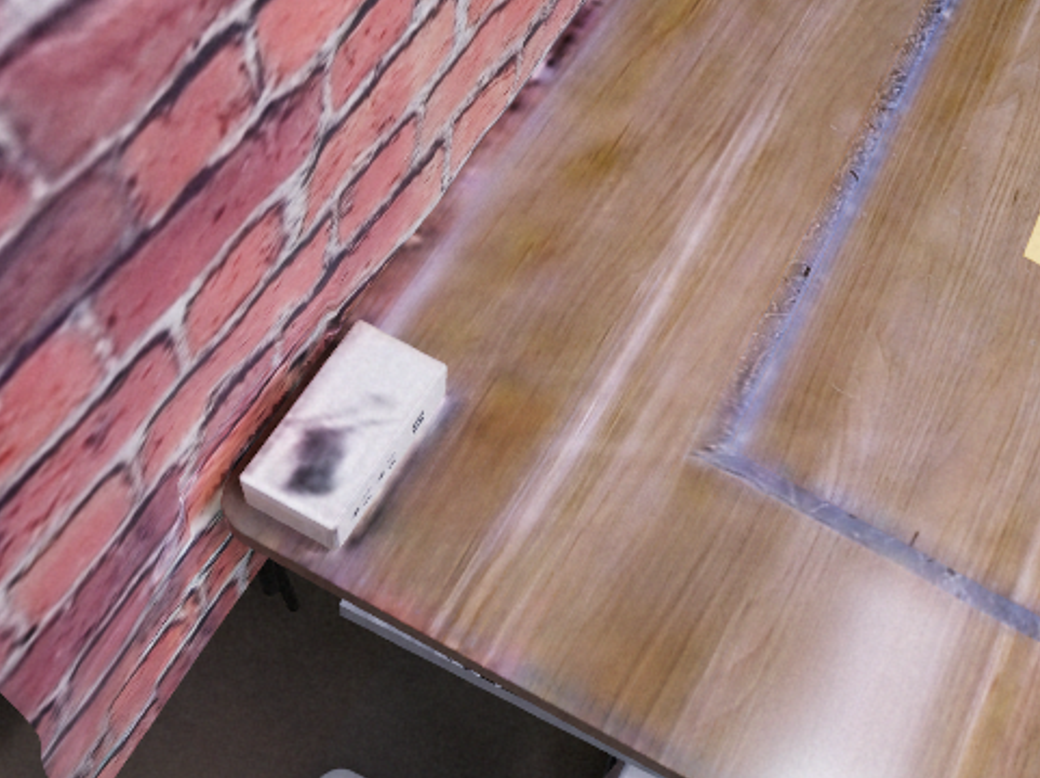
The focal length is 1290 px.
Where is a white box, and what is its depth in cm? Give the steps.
Pixel: (329, 420)
Edges: (282, 522), (404, 343)
Span in the image = sqrt((404 - 282)^2 + (522 - 343)^2) = 217 px
Real span: about 14.4 cm
Depth = focal length * real span / span in the image = 1290 * 14.4 / 217 = 85.6 cm
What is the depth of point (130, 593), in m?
0.812
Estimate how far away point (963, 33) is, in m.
1.203
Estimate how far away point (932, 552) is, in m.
0.951
